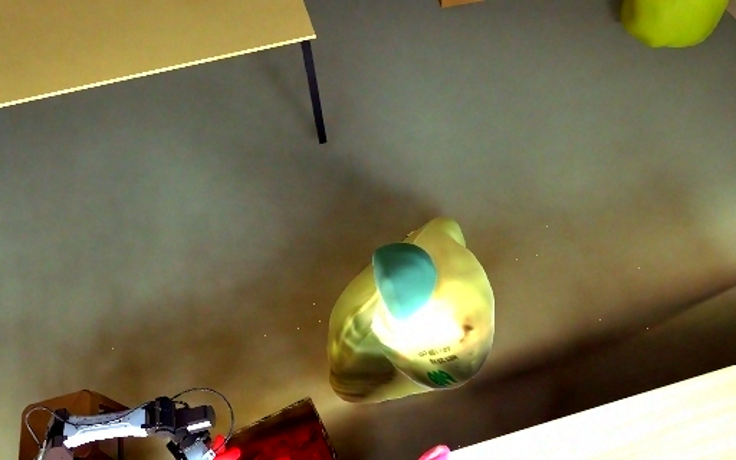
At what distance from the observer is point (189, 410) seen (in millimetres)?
1469

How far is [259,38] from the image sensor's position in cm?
284.4

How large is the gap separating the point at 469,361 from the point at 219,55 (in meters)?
1.82

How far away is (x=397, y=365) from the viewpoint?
7.491 ft

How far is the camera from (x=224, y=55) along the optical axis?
2.79 metres

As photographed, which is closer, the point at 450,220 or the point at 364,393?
the point at 364,393

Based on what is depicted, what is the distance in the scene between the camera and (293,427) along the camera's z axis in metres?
2.23

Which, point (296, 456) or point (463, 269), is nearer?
point (463, 269)

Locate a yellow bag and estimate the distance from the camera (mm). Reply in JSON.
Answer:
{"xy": [377, 368], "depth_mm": 2386}

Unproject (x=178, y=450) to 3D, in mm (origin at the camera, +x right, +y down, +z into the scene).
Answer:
(-477, 557, 1483)

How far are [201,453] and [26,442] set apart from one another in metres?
1.00

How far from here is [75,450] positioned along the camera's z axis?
207.2cm

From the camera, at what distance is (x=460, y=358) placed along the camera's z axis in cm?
207.2

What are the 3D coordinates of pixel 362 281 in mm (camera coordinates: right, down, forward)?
(-23, 238, 2739)

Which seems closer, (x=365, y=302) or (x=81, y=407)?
(x=81, y=407)

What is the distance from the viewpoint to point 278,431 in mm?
2191

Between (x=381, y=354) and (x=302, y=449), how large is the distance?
466mm

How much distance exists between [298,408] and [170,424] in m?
0.75
